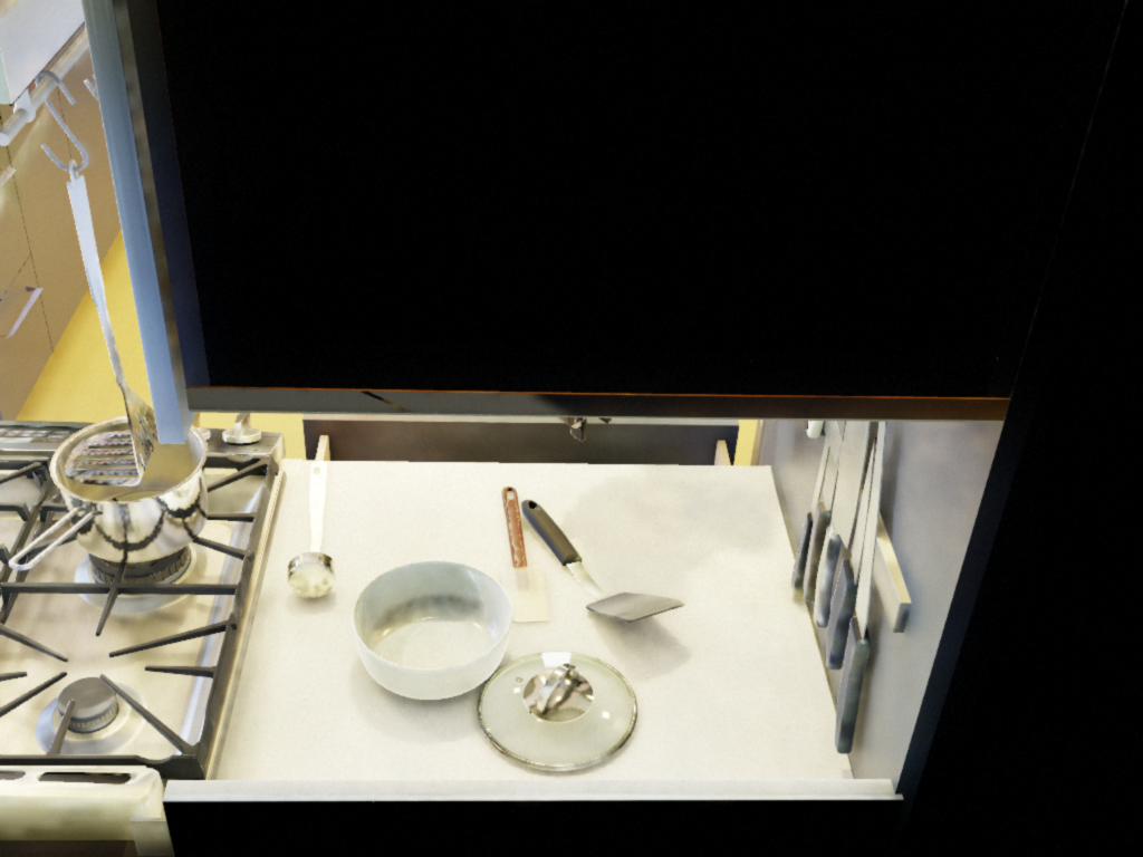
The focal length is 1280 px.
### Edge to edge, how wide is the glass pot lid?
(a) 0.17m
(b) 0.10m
(a) 0.17m

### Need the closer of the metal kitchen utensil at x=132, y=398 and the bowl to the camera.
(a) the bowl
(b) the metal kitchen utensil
(b) the metal kitchen utensil

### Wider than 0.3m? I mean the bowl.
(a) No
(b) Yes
(a) No

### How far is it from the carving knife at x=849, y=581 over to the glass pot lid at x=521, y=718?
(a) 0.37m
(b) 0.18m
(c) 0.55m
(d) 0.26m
(a) 0.37m

